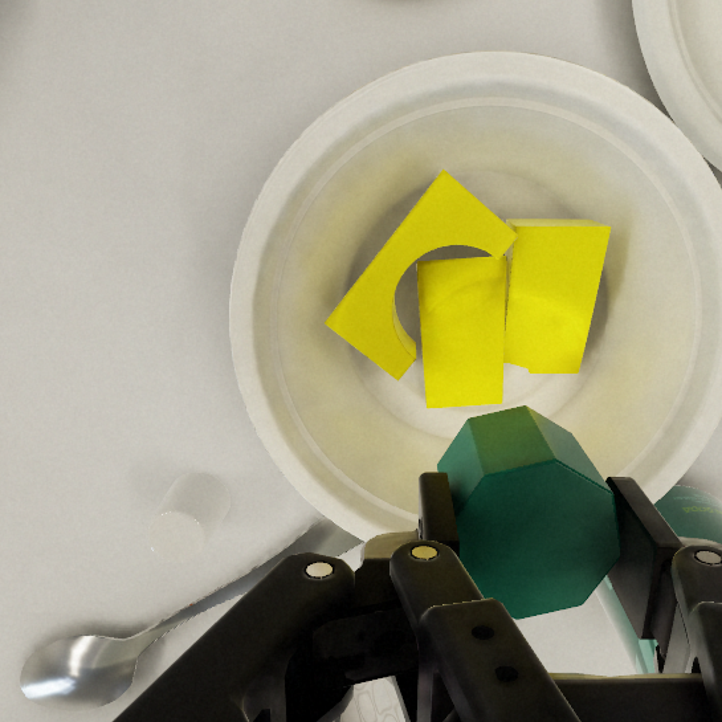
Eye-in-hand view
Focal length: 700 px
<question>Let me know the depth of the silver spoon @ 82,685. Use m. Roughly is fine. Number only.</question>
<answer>0.30</answer>
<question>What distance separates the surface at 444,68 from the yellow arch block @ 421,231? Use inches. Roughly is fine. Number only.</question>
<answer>2</answer>
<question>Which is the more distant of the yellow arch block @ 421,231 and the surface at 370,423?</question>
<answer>surface at 370,423</answer>
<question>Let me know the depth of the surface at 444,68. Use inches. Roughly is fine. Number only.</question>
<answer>8</answer>
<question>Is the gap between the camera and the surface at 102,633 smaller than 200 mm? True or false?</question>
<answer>false</answer>
